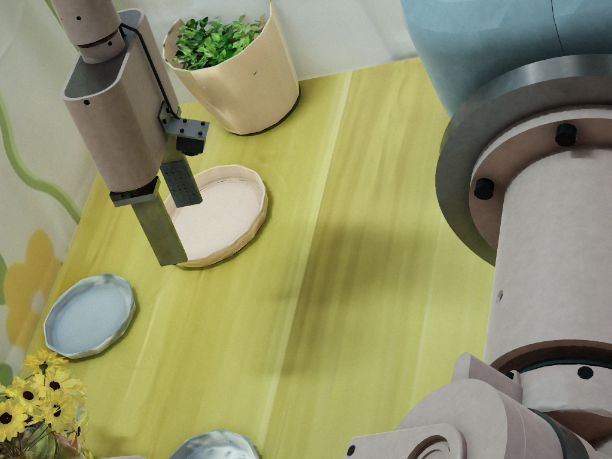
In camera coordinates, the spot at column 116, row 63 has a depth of 109.0 centimetres.
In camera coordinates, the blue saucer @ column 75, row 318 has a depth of 146.0 centimetres.
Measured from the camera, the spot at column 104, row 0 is 107.7 centimetres away.
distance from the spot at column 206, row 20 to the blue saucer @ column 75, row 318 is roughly 37.5 centimetres
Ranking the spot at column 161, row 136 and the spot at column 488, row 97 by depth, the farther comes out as the spot at column 161, row 136.
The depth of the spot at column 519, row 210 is 63.6 centimetres.
